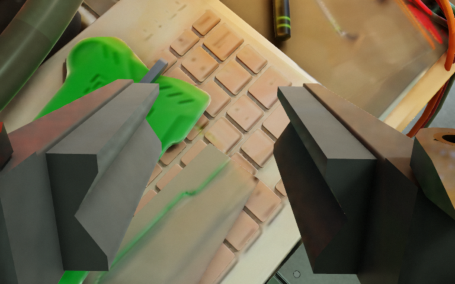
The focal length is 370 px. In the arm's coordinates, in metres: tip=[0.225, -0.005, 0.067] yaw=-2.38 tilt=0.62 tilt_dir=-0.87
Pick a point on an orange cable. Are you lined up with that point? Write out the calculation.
Orange cable: pixel (449, 25)
Where the gripper would land if lowered vertically: (212, 166)
Gap right in the image: about 0.132 m
Gap up in the image: about 0.086 m
Image right, in the arm's axes = (cos(yaw), sin(yaw)) = (cos(-2.38), sin(-2.38)) = (-0.724, -0.690)
Image up, in the arm's axes = (-sin(yaw), cos(yaw)) = (0.690, -0.724)
Move = gap right * image right + gap up * image up = 0.132 * (-0.724, -0.690) + 0.086 * (0.690, -0.724) = (-0.036, -0.153) m
Target = tip + move = (0.225, -0.005) + (-0.036, -0.153) = (0.189, -0.158) m
Length of the move = sqrt((-0.036)^2 + (-0.153)^2) = 0.157 m
Lined up (within 0.02 m)? 0.157 >= 0.02, so no
